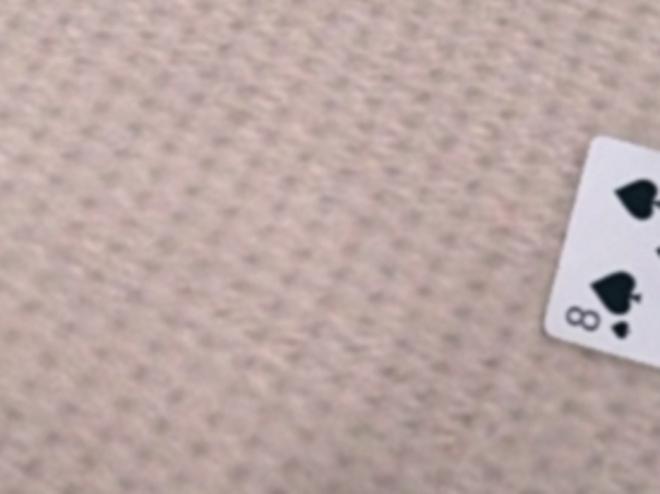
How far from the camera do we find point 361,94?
22.5 centimetres

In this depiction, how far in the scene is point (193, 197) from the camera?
221mm

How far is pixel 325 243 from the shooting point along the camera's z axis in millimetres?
219

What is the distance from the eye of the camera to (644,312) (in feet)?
0.695

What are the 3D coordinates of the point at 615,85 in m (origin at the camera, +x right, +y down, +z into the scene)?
(0.080, -0.046, 0.224)

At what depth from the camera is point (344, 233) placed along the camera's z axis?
0.220m

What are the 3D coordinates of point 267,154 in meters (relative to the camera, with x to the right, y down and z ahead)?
(-0.017, -0.026, 0.223)

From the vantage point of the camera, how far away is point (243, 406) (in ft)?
0.703

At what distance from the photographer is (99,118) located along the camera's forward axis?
0.225 m

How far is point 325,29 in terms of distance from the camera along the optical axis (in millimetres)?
227

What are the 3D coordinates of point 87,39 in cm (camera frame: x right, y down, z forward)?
(-6.9, -6.0, 22.8)

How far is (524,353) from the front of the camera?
0.215 meters
